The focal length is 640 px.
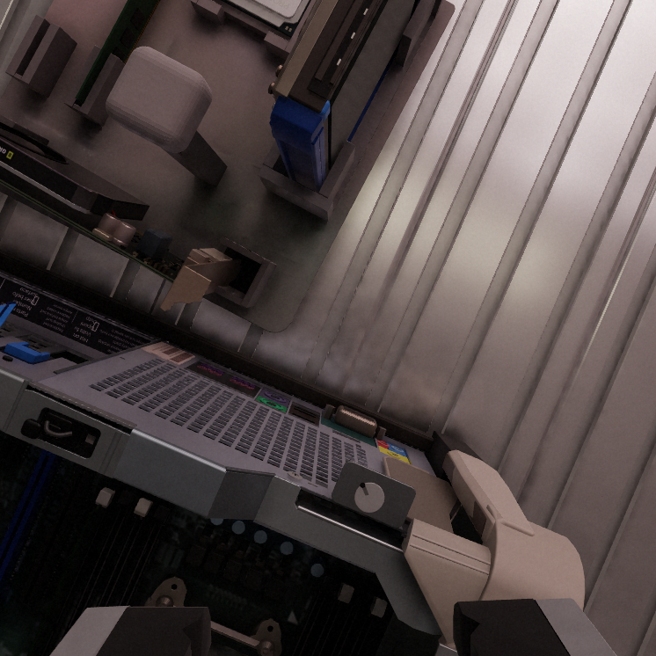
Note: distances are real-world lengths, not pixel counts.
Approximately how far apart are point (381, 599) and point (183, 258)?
213 millimetres

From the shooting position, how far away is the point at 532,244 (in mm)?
369

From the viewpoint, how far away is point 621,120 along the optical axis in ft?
1.195

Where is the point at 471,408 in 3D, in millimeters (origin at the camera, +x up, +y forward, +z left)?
(-47, 375, -84)

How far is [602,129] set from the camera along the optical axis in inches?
14.36

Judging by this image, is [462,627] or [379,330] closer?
[462,627]

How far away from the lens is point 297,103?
0.699 feet

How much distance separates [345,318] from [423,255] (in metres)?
0.059

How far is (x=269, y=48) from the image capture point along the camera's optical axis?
1.160ft

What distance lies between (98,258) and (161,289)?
40 mm

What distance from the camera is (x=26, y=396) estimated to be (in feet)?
0.668

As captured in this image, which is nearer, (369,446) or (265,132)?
(369,446)

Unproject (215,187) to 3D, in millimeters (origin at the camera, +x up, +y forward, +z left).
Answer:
(81, 364, 64)

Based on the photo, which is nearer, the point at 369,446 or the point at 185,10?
the point at 369,446

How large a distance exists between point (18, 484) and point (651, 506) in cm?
35.8

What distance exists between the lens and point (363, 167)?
0.363 m

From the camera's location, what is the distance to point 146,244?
308 mm
